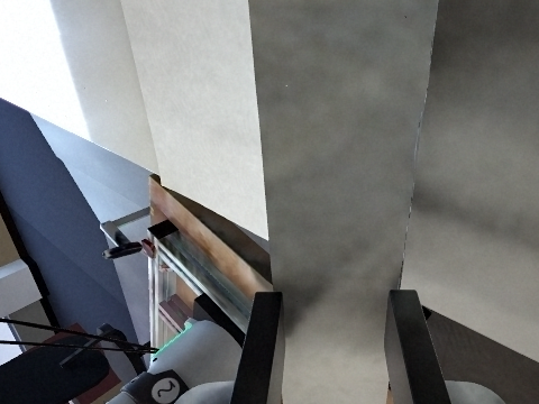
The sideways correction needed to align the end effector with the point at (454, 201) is six centimetres to the right.
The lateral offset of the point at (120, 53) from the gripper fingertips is seventeen centimetres to the left.
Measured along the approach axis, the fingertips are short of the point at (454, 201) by nine centimetres.
